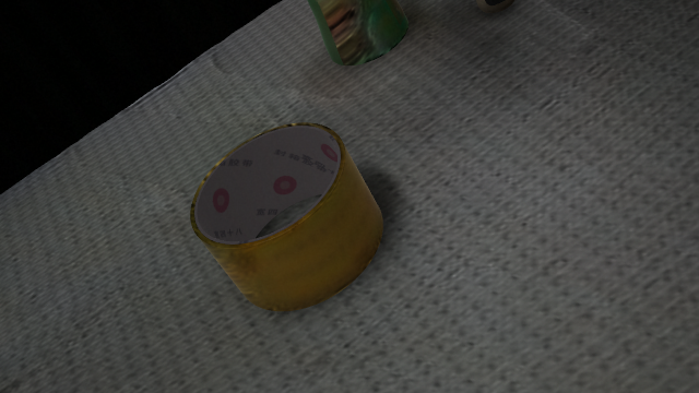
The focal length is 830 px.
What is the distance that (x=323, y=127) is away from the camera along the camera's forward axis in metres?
0.426

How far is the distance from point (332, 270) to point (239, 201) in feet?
0.266

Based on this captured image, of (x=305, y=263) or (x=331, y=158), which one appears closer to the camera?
(x=305, y=263)

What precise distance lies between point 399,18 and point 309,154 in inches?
5.84

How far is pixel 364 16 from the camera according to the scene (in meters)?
0.531

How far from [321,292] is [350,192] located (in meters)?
0.051

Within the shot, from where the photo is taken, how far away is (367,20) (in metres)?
0.533

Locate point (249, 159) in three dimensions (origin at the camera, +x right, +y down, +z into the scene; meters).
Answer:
(-0.054, -0.020, 0.449)

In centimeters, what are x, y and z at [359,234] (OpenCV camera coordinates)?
(0.5, 1.9, 40.8)

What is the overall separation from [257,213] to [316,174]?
40 mm

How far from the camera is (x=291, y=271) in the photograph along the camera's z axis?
1.296 feet

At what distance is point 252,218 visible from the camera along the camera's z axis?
0.464m

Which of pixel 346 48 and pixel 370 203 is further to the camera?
pixel 346 48

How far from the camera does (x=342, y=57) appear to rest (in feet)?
1.814

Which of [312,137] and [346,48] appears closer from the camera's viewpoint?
[312,137]

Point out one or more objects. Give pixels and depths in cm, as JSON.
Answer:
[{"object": "yellow tape roll", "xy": [282, 274], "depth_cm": 39.6}]

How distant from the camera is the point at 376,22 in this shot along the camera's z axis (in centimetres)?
53.6

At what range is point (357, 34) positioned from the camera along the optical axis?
0.537m
